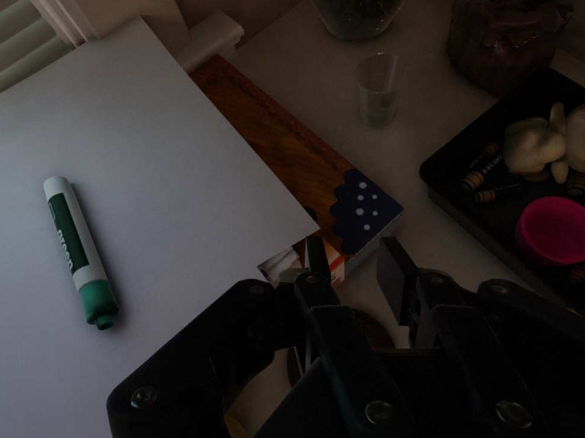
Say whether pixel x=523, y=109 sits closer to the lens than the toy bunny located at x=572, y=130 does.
no
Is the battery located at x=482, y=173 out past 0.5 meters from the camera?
no
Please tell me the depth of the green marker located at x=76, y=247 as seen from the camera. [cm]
roughly 23.9 centimeters
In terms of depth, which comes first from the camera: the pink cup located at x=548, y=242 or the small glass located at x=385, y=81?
the pink cup
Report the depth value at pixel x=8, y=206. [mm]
roughly 279 millimeters
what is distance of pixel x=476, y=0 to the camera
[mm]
roughly 345 millimeters
